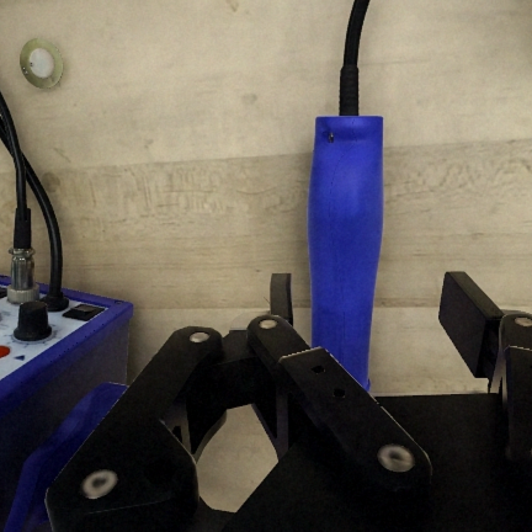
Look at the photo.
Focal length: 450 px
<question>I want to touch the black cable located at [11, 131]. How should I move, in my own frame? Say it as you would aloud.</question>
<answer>nineteen centimetres left / five centimetres up / eleven centimetres forward</answer>
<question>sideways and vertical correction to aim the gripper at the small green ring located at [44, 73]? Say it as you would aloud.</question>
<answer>seventeen centimetres left / eight centimetres up</answer>
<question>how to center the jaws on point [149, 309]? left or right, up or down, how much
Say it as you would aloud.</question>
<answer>twelve centimetres left / six centimetres down</answer>
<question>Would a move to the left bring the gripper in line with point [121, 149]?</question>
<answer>yes</answer>
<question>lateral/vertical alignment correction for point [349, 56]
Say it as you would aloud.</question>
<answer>zero centimetres left / nine centimetres up</answer>
